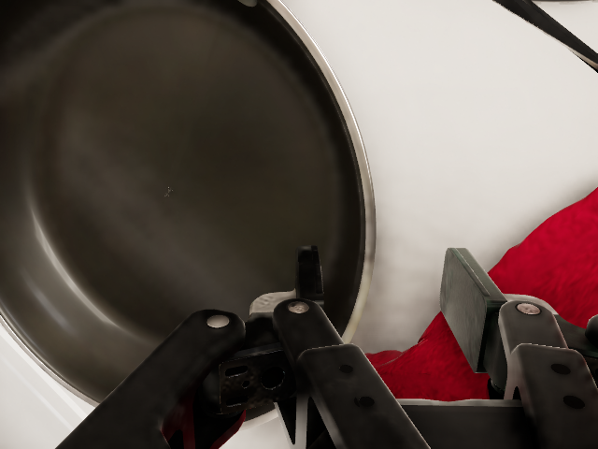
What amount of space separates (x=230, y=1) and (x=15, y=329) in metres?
0.18

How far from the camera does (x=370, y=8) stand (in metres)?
0.20

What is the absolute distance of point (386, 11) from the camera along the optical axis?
194 mm

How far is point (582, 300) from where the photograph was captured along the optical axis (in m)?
0.18

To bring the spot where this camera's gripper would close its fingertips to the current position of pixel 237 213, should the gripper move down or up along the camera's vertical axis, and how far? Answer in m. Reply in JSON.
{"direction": "up", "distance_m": 0.020}

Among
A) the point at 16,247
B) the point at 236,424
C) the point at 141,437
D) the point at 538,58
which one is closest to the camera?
the point at 141,437

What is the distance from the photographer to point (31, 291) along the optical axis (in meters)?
0.27

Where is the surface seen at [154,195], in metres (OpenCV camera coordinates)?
(-0.066, -0.013, 0.243)

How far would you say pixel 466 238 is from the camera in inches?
8.22

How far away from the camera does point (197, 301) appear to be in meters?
0.25

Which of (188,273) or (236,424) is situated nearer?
(236,424)

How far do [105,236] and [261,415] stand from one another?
0.385 ft

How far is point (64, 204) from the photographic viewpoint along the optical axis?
0.872 feet

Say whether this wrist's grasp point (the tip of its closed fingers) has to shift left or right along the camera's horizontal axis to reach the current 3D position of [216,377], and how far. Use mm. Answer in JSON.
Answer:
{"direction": "left", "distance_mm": 43}

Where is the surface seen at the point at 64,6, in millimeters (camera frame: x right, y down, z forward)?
(-98, -92, 222)

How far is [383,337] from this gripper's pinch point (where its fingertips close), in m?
0.08

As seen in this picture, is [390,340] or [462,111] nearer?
[462,111]

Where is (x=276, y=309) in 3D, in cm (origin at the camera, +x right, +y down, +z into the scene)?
(-0.5, 1.9, 12.2)

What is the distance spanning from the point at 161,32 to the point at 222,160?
0.06m

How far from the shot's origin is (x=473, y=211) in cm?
20.5

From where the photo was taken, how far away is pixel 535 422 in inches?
3.33

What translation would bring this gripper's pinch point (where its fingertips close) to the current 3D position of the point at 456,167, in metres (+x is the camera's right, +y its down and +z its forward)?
(0.035, -0.037, 0.031)

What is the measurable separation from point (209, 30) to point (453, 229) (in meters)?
0.13

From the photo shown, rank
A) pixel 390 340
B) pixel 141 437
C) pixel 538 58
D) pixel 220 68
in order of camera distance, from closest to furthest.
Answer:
pixel 141 437, pixel 538 58, pixel 220 68, pixel 390 340

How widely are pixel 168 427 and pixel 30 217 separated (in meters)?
0.22

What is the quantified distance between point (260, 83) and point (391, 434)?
16.1cm

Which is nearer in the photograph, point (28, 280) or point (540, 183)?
point (540, 183)
